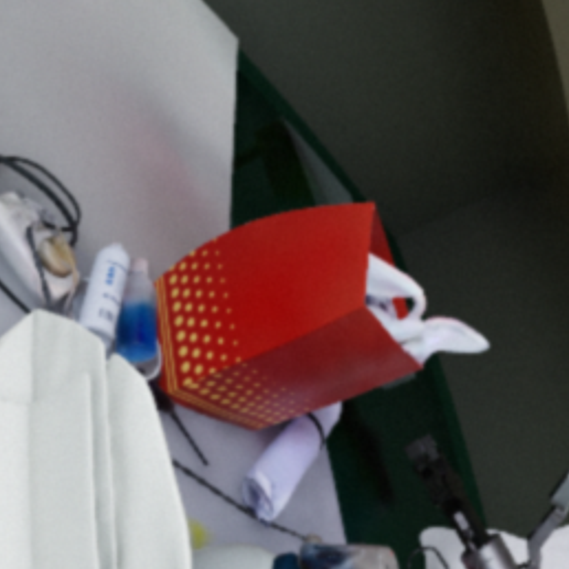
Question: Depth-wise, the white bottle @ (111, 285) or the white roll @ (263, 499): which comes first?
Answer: white bottle

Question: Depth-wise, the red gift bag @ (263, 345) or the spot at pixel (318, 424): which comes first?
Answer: red gift bag @ (263, 345)

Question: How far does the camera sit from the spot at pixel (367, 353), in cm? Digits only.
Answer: 58.5

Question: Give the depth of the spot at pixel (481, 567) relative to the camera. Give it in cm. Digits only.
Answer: 54.6

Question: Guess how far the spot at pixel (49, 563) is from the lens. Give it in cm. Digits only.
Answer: 23.8

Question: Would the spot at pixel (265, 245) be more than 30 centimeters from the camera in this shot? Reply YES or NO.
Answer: YES.

